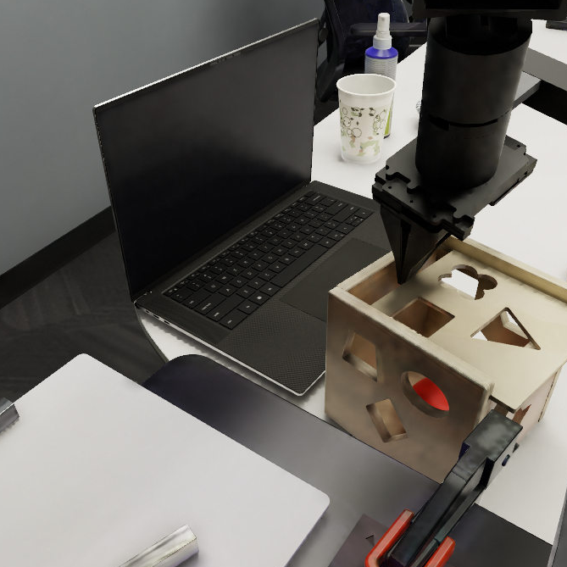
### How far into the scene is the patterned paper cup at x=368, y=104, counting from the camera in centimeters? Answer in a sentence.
The patterned paper cup at x=368, y=104 sits 87.4 centimeters from the camera.

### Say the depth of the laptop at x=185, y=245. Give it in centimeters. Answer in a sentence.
Seen from the camera, the laptop at x=185, y=245 lies at a depth of 70.0 centimeters.

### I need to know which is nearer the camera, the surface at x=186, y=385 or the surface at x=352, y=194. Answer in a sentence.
Weighing the surface at x=186, y=385 against the surface at x=352, y=194 for camera distance, the nearer is the surface at x=186, y=385.

